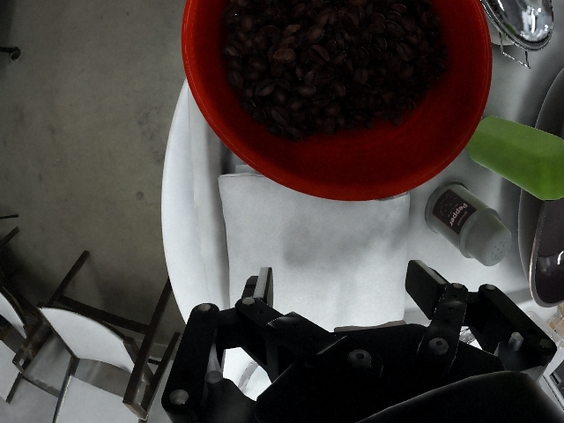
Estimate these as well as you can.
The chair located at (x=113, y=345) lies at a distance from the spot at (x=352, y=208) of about 109 cm.
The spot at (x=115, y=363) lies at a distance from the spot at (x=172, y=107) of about 115 cm.
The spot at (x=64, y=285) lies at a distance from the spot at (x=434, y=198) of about 134 cm.
